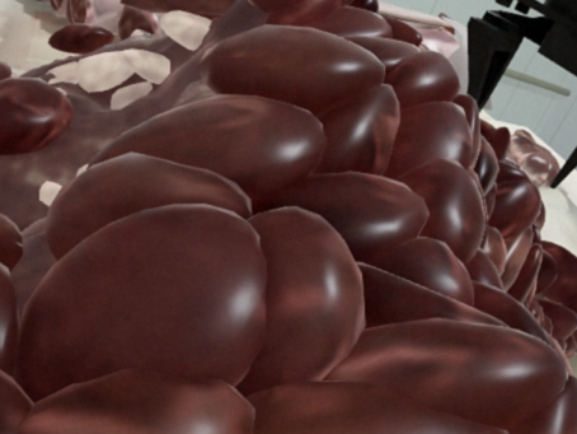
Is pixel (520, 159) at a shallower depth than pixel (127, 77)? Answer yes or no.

no

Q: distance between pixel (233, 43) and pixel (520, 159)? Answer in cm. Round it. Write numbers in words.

thirty centimetres

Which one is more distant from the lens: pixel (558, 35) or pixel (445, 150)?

pixel (558, 35)

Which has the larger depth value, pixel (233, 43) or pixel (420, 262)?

pixel (233, 43)

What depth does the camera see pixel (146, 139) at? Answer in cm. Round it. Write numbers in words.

eight centimetres

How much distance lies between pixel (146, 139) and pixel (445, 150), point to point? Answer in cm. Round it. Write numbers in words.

six centimetres

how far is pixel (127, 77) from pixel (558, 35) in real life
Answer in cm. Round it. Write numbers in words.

twenty-three centimetres

